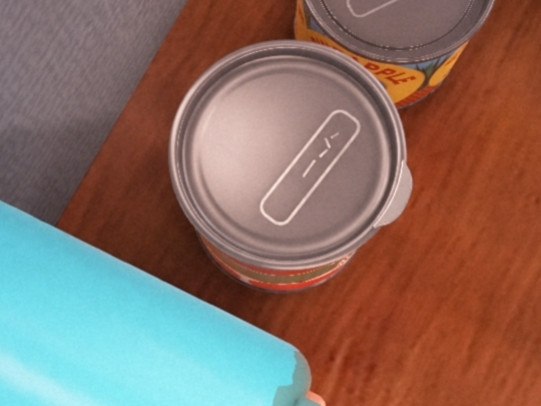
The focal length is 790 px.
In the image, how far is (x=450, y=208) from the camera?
305 millimetres

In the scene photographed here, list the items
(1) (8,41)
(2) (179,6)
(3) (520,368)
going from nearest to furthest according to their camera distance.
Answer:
1. (1) (8,41)
2. (3) (520,368)
3. (2) (179,6)

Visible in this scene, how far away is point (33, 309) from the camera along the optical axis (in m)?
0.147

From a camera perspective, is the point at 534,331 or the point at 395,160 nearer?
the point at 395,160

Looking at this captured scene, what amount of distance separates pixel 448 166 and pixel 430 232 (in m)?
0.027

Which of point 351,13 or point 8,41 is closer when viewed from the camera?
point 8,41

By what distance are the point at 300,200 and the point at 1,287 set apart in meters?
0.100

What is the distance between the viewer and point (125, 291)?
0.157 metres

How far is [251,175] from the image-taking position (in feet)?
0.749

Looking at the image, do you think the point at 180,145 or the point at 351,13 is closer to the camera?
the point at 180,145

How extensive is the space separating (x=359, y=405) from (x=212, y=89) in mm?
131

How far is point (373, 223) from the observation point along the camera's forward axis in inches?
8.75

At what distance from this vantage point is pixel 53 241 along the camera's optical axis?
164 millimetres

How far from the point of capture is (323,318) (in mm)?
297

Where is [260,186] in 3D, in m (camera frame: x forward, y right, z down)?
(0.228, -0.003, -0.005)

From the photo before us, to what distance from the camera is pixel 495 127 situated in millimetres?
311

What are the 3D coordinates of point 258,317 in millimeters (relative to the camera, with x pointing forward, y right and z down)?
(296, -4, 43)

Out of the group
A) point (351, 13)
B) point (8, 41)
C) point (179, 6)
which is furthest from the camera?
point (179, 6)

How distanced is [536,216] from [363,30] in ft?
0.338

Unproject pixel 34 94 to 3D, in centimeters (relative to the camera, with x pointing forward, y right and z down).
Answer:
(22.9, -6.9, -3.2)

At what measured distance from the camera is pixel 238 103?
232 mm

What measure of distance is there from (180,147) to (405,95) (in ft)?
0.346
